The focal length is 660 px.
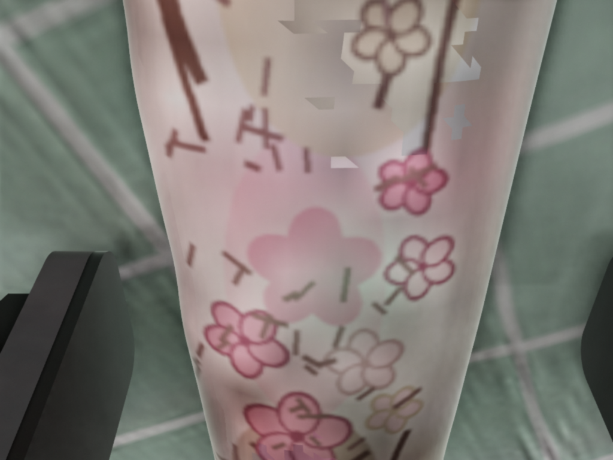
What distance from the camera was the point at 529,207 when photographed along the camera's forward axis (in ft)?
0.310

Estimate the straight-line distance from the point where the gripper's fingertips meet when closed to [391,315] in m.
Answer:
0.014

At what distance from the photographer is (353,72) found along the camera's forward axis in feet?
0.204

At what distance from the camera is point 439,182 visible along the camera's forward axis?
0.069m

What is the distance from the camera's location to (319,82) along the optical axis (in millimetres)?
63

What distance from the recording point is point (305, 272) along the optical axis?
7.2 cm

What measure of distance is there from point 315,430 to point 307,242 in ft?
0.084

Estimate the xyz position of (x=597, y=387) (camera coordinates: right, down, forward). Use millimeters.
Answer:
(39, 21, 89)

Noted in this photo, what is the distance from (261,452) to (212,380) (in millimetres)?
11

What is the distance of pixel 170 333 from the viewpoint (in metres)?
0.115

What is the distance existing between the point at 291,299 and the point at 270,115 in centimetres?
2.1

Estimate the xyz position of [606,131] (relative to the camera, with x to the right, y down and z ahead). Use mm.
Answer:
(39, -13, 87)

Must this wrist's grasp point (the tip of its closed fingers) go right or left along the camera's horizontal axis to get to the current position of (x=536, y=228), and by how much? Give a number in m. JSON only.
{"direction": "right", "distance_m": 0.026}

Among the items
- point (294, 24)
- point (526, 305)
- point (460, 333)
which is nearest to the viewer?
point (294, 24)

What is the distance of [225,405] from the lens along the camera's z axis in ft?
0.277

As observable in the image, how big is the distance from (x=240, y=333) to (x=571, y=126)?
0.050 m

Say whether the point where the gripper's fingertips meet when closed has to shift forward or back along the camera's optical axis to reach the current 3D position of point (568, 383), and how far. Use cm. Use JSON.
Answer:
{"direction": "forward", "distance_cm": 2.8}

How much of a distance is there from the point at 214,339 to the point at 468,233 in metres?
0.032

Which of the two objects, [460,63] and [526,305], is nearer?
[460,63]

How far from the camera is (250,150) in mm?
66

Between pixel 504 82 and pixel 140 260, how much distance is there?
0.062 m

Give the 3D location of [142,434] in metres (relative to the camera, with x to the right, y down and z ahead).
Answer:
(-0.033, 0.041, 0.133)

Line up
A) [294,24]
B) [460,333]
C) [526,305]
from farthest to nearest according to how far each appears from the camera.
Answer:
[526,305] → [460,333] → [294,24]

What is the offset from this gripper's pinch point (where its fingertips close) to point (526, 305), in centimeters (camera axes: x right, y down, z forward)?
(2.8, 0.2, 1.7)

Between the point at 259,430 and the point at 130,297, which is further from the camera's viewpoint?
the point at 130,297

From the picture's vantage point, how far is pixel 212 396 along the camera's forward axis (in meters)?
0.086
